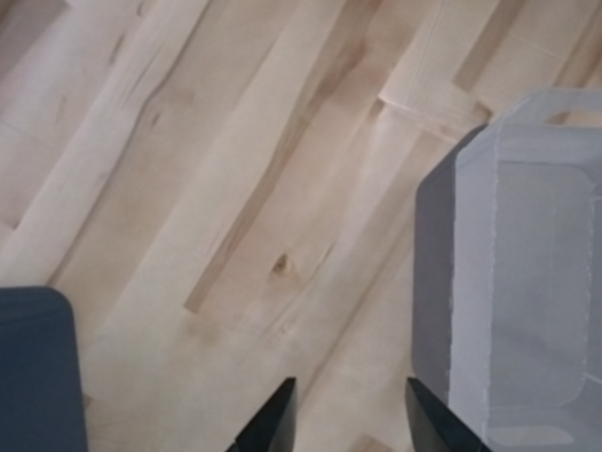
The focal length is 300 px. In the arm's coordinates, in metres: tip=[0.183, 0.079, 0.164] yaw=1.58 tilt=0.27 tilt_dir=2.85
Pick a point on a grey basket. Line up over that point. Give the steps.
Grey basket: at (427, 213)
Where the gripper would land: (329, 310)
Gap right in the picture ≈ 0.066 m
Gap up in the picture ≈ 0.076 m
Picture right, in the arm's axes = (cos(yaw), sin(yaw)) = (cos(1.58), sin(1.58)) = (-0.009, 1.000)
Picture up, in the arm's axes = (-sin(yaw), cos(yaw)) = (-1.000, -0.009)
Move = gap right · picture right + gap up · picture up = 0.066 · (-0.009, 1.000) + 0.076 · (-1.000, -0.009) = (-0.077, 0.065) m
Goal = tip + move = (0.183, 0.079) + (-0.077, 0.065) = (0.106, 0.144) m
Distance to move = √((-0.077)² + 0.065²) = 0.101 m
Lined up before moving (within 0.02 m)? 0.101 ≥ 0.02, so no
